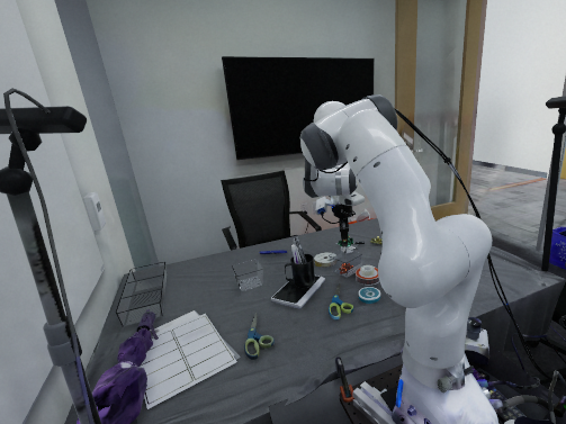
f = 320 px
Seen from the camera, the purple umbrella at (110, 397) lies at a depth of 75 cm.
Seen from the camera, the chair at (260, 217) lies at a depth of 231 cm.
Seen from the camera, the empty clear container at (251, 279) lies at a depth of 122 cm.
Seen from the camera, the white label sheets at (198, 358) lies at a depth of 93 cm.
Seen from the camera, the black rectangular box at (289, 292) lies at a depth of 114 cm.
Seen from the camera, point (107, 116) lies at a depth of 240 cm.
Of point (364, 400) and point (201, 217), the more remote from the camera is point (201, 217).
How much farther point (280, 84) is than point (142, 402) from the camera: 165 cm.
